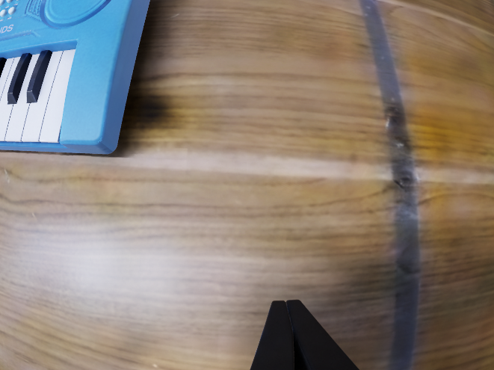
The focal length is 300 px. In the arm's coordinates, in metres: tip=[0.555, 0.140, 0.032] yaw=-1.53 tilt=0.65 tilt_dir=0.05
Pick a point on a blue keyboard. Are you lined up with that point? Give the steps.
Blue keyboard: at (57, 24)
Where the gripper would land if it went straight down: (259, 279)
Offset right in the picture: about -0.141 m
Offset up in the picture: about 0.161 m
Picture right, in the arm's axes = (cos(yaw), sin(yaw)) = (cos(-1.53), sin(-1.53)) = (0.041, -0.999)
Picture up, in the arm's axes = (-sin(yaw), cos(yaw)) = (0.999, 0.041)
Move = offset right * picture right + offset up * picture up = -0.141 * (0.041, -0.999) + 0.161 * (0.999, 0.041) = (0.155, 0.147) m
New position = tip + move = (0.555, 0.140) + (0.155, 0.147) = (0.710, 0.287) m
Length of the move = sqrt(0.155^2 + 0.147^2) = 0.214 m
Lined up (within 0.02 m)? 0.214 >= 0.02, so no
